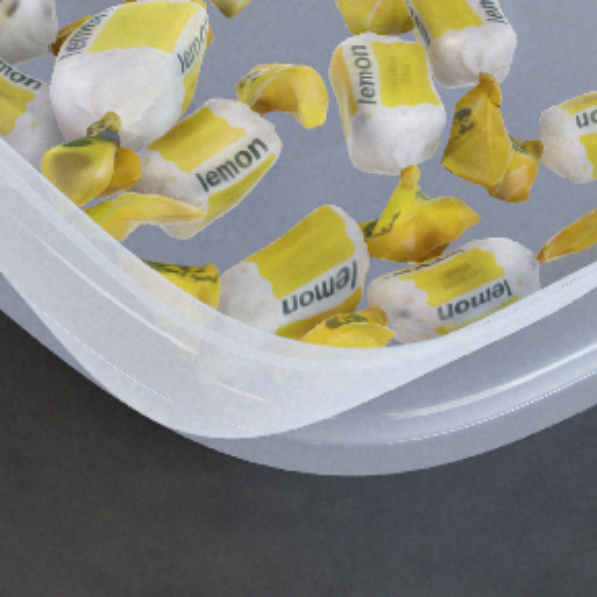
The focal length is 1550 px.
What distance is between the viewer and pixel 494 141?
248 mm

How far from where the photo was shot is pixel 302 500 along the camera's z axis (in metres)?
0.229

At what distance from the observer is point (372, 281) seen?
0.238 meters

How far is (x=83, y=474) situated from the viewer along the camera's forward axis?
0.743 ft

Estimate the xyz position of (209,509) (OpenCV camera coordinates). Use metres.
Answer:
(-0.013, 0.031, 0.226)

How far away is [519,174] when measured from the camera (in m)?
0.249

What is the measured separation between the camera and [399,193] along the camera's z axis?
0.802 ft

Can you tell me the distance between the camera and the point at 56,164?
229 mm

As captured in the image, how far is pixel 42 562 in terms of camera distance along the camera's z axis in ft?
0.720

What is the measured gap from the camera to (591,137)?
253 mm

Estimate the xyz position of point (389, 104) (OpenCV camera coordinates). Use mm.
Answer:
(14, -30, 245)
